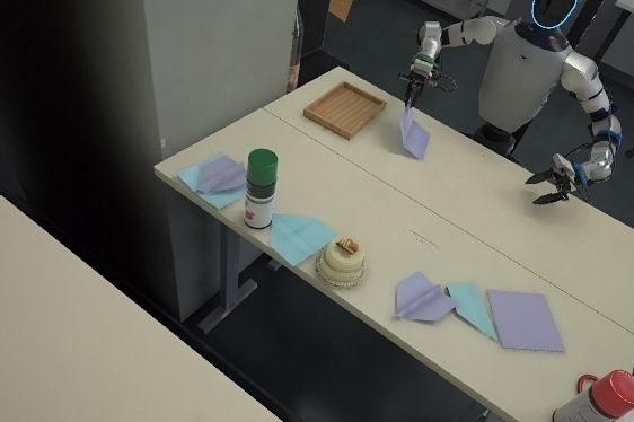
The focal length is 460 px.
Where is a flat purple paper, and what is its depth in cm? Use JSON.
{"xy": [513, 310], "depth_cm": 101.4}
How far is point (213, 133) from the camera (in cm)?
119.0
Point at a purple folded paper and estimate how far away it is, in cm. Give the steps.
Location: (222, 172)
Edge pixels: (201, 177), (244, 169)
Span in the image = sqrt((244 - 201)^2 + (177 - 169)^2) = 44 px
Physical span: about 10.3 cm
Depth = focal length * physical span / span in the image = 460 * 10.3 / 44 = 107.7 cm
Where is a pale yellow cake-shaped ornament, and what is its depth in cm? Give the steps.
Location: (345, 256)
Edge pixels: (325, 281), (362, 245)
Span in the image = sqrt((362 - 325)^2 + (281 - 245)^2) = 52 px
Physical span: about 10.7 cm
Depth = focal length * physical span / span in the image = 460 * 10.7 / 52 = 94.7 cm
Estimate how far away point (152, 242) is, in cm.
138.1
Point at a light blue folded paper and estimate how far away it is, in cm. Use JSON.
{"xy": [291, 229], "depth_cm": 102.6}
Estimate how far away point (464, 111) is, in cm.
310.4
